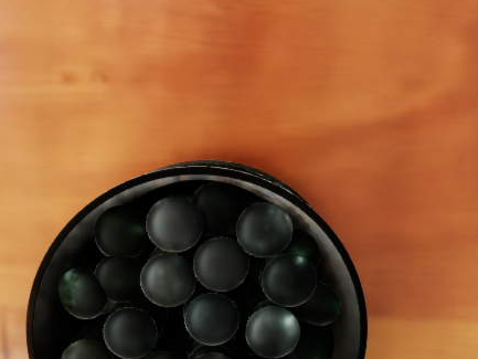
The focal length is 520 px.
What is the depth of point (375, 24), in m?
0.227
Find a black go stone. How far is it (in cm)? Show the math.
Position in the image: (213, 271)
Opposite edges: (193, 264), (249, 264)
Span in pixels = 249 - 193 = 56 px
True span ≈ 2.1 cm
Depth = focal length * true span / span in pixels = 520 * 2.1 / 56 = 19.5 cm
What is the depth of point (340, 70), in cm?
23.1
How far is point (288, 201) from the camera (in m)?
0.183
